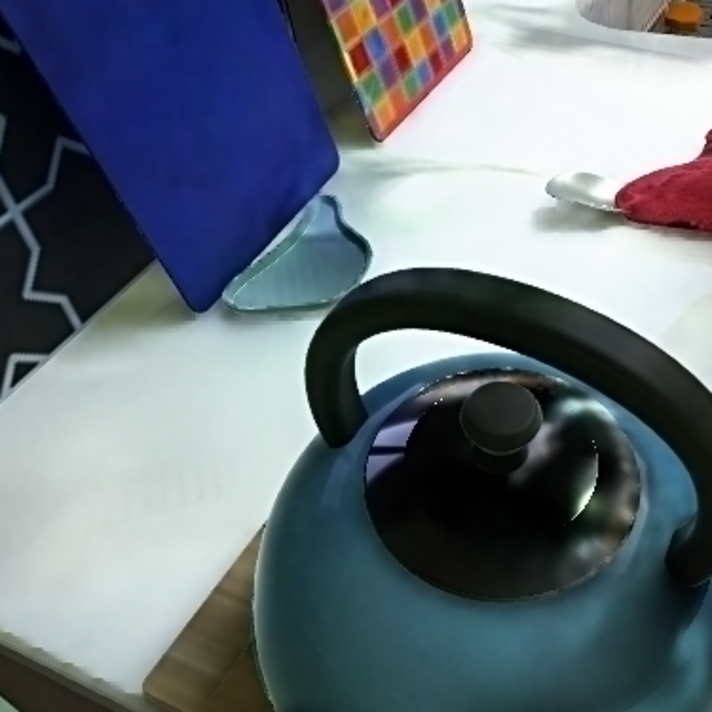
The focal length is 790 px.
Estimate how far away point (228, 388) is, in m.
0.551
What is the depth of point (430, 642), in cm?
25.7
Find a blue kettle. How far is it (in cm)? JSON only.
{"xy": [346, 635], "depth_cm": 26.8}
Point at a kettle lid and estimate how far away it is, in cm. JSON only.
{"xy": [483, 452], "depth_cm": 27.5}
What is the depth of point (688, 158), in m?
0.724
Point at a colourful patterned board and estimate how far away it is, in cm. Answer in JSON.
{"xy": [403, 2], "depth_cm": 77.5}
